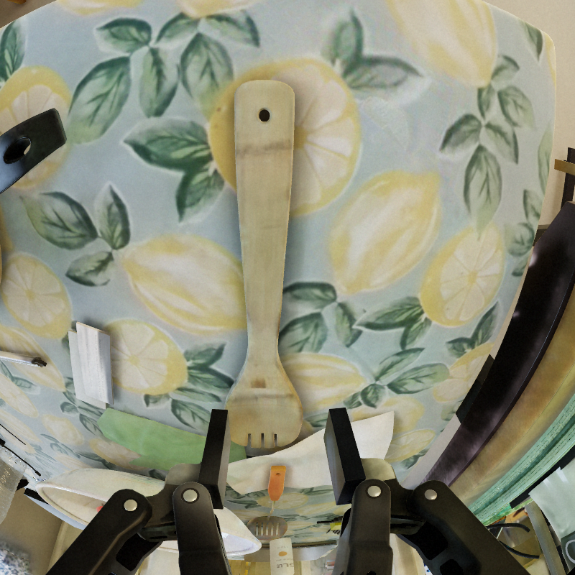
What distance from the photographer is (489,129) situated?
131 millimetres

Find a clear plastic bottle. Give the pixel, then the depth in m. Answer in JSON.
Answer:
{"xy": [6, 467], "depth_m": 0.295}

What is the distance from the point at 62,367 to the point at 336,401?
0.775 feet

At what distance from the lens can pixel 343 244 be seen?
0.534ft

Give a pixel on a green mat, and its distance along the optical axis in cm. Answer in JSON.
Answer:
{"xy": [159, 451], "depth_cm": 26.9}

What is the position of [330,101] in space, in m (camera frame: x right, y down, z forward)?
(0.022, -0.088, 0.123)

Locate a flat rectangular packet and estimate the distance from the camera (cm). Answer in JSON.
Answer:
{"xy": [92, 368], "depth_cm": 19.6}

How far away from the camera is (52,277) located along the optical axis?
0.525 ft

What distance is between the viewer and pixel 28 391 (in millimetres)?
226

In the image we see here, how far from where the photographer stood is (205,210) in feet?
0.48

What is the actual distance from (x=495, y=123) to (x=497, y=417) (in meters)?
0.29

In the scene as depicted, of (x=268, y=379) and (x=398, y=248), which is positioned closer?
(x=398, y=248)

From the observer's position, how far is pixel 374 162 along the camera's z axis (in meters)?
0.14

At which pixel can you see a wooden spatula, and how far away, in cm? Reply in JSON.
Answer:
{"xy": [259, 174], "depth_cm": 13.1}

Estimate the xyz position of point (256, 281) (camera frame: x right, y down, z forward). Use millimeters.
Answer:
(-16, -3, 161)

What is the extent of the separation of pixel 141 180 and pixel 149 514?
14.7 centimetres

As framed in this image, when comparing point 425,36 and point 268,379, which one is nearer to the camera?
point 425,36

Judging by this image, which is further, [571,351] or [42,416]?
[42,416]

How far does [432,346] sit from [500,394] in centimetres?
13.9

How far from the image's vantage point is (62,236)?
14.6 cm

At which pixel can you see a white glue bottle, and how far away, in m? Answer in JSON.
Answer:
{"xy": [283, 556], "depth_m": 0.479}

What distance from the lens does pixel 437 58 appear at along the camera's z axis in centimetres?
11.1

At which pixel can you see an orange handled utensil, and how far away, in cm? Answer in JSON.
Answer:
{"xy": [277, 476], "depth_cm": 29.0}
